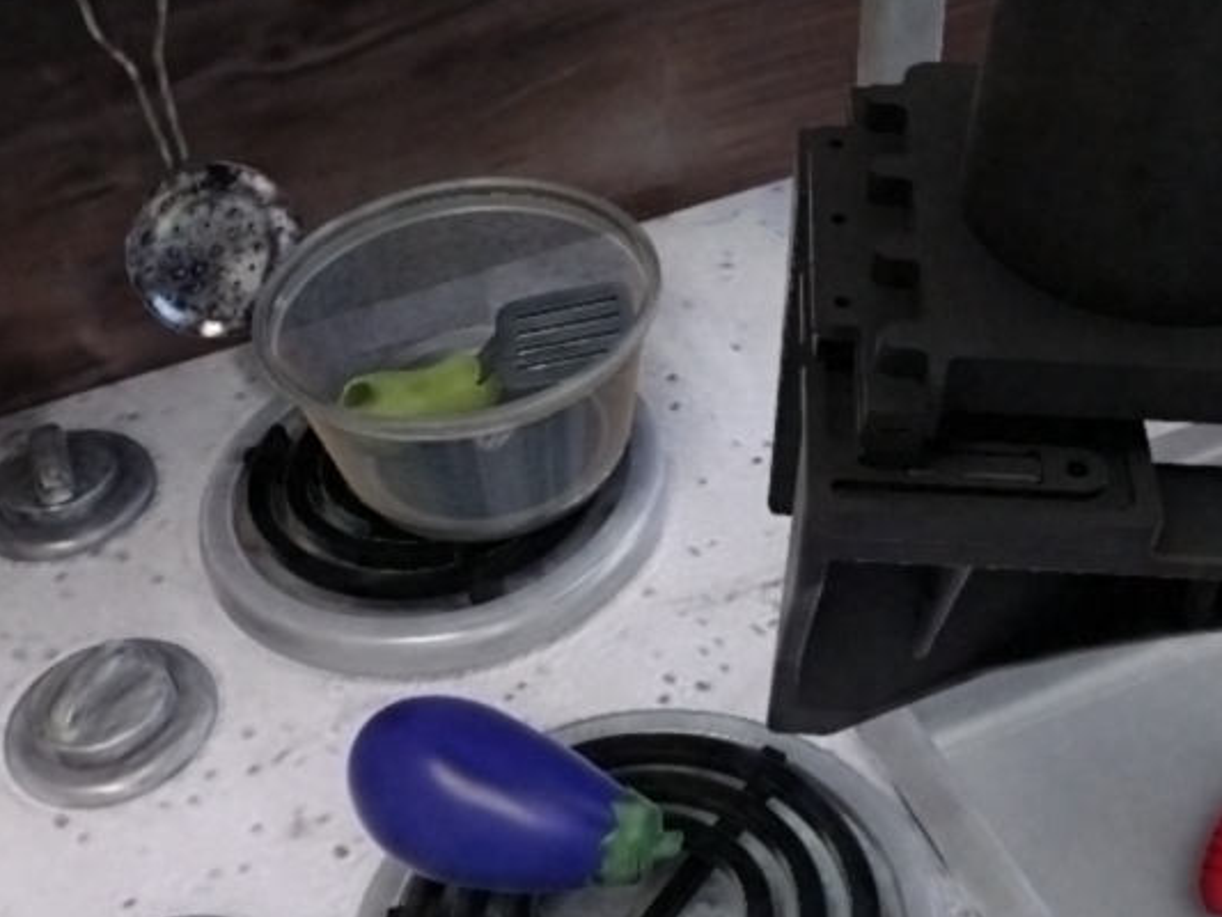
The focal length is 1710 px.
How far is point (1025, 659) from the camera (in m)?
0.284
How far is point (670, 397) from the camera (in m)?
0.522
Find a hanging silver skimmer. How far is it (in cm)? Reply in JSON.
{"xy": [177, 196], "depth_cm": 45.8}
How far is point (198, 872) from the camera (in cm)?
41.0
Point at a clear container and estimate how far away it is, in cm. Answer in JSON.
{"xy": [523, 457], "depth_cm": 42.6}
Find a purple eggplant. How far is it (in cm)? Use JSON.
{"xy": [489, 801], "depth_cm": 35.1}
